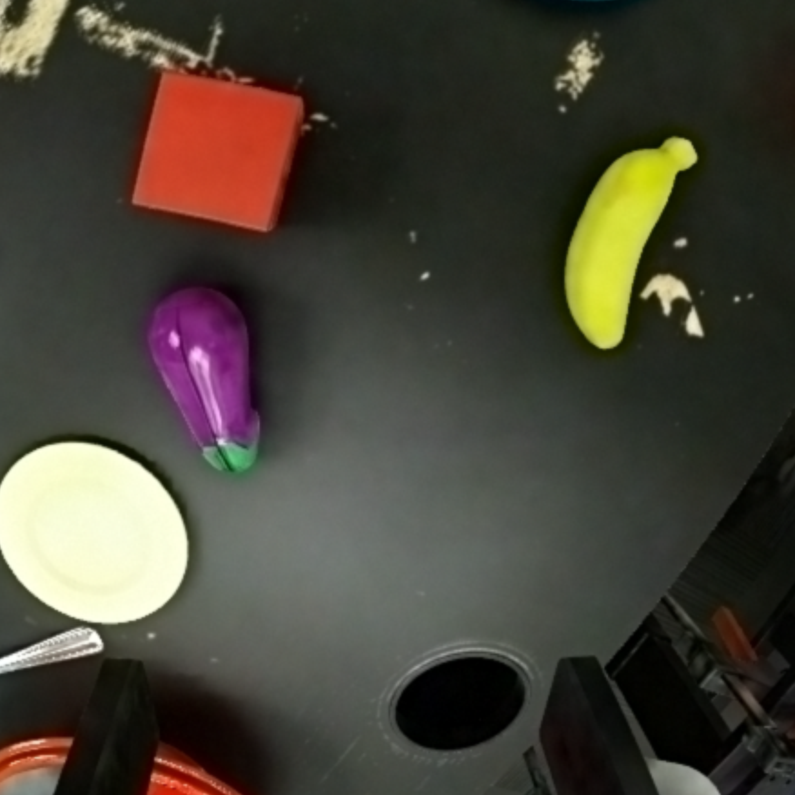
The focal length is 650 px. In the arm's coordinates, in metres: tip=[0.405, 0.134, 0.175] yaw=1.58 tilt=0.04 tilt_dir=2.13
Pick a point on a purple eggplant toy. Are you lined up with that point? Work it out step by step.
Purple eggplant toy: pixel (222, 422)
Spot straight below the gripper: (328, 403)
Gap right in the image ≈ -0.041 m
Gap up in the image ≈ 0.003 m
Image right, in the arm's axes = (cos(yaw), sin(yaw)) = (cos(1.58), sin(1.58)) = (-0.009, 1.000)
Image up, in the arm's axes = (-sin(yaw), cos(yaw)) = (-1.000, -0.009)
Move = gap right · image right + gap up · image up = -0.041 · (-0.009, 1.000) + 0.003 · (-1.000, -0.009) = (-0.003, -0.041) m
New position = tip + move = (0.405, 0.134) + (-0.003, -0.041) = (0.402, 0.093) m
Length of the move = √((-0.003)² + (-0.041)²) = 0.041 m
Lined up (within 0.02 m)? 0.041 ≥ 0.02, so no
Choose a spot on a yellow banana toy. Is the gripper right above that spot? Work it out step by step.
Yellow banana toy: pixel (621, 235)
Spot straight below the gripper: (328, 403)
Gap right in the image ≈ 0.109 m
Gap up in the image ≈ 0.076 m
Image right, in the arm's axes = (cos(yaw), sin(yaw)) = (cos(1.58), sin(1.58)) = (-0.009, 1.000)
Image up, in the arm's axes = (-sin(yaw), cos(yaw)) = (-1.000, -0.009)
Move = gap right · image right + gap up · image up = 0.109 · (-0.009, 1.000) + 0.076 · (-1.000, -0.009) = (-0.077, 0.108) m
New position = tip + move = (0.405, 0.134) + (-0.077, 0.108) = (0.328, 0.242) m
Length of the move = √((-0.077)² + 0.108²) = 0.133 m
Lined up (within 0.02 m)? 0.133 ≥ 0.02, so no
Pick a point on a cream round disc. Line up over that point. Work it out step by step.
Cream round disc: pixel (88, 569)
Spot straight below the gripper: (328, 403)
Gap right in the image ≈ -0.116 m
Gap up in the image ≈ -0.080 m
Image right, in the arm's axes = (cos(yaw), sin(yaw)) = (cos(1.58), sin(1.58)) = (-0.009, 1.000)
Image up, in the arm's axes = (-sin(yaw), cos(yaw)) = (-1.000, -0.009)
Move = gap right · image right + gap up · image up = -0.116 · (-0.009, 1.000) + (-0.080) · (-1.000, -0.009) = (0.081, -0.115) m
New position = tip + move = (0.405, 0.134) + (0.081, -0.115) = (0.486, 0.019) m
Length of the move = √(0.081² + (-0.115)²) = 0.141 m
Lined up before the move (within 0.02 m)? 0.141 ≥ 0.02, so no
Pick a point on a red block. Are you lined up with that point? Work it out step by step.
Red block: pixel (253, 142)
Spot straight below the gripper: (328, 403)
Gap right in the image ≈ -0.025 m
Gap up in the image ≈ 0.103 m
Image right, in the arm's axes = (cos(yaw), sin(yaw)) = (cos(1.58), sin(1.58)) = (-0.009, 1.000)
Image up, in the arm's axes = (-sin(yaw), cos(yaw)) = (-1.000, -0.009)
Move = gap right · image right + gap up · image up = -0.025 · (-0.009, 1.000) + 0.103 · (-1.000, -0.009) = (-0.103, -0.026) m
New position = tip + move = (0.405, 0.134) + (-0.103, -0.026) = (0.302, 0.108) m
Length of the move = √((-0.103)² + (-0.026)²) = 0.106 m
Lined up (within 0.02 m)? 0.106 ≥ 0.02, so no
